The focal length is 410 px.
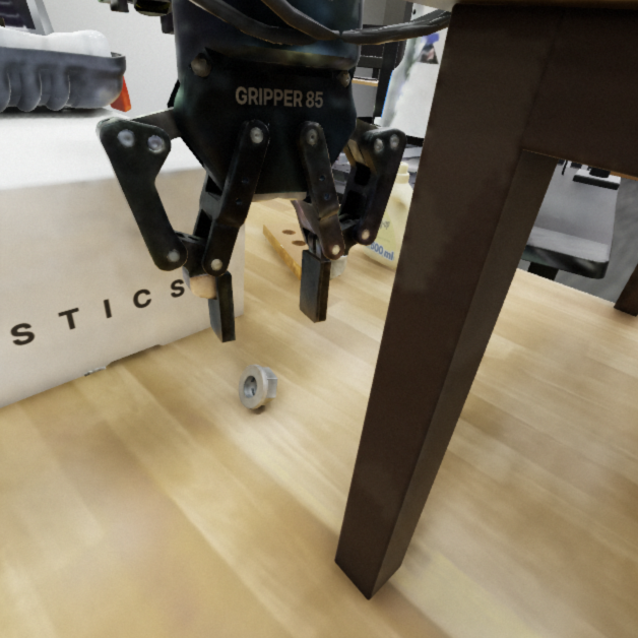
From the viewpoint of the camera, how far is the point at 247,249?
41.4cm

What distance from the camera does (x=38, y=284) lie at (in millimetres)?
201

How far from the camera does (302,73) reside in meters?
0.17

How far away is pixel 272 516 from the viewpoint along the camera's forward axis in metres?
0.18

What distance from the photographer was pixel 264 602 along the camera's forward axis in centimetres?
15.2

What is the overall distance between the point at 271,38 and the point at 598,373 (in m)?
0.30

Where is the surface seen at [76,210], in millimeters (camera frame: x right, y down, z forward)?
(-116, -52, 198)

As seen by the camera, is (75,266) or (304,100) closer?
(304,100)

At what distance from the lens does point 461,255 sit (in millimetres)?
82

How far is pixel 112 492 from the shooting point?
0.18 m

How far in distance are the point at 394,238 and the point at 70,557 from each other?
1.086ft

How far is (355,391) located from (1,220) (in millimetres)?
196

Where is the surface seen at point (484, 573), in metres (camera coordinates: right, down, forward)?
(0.067, 0.104, 0.168)

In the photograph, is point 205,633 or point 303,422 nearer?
point 205,633

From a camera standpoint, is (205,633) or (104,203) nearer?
(205,633)

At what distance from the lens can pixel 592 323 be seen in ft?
1.16

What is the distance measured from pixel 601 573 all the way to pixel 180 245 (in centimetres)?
22.4
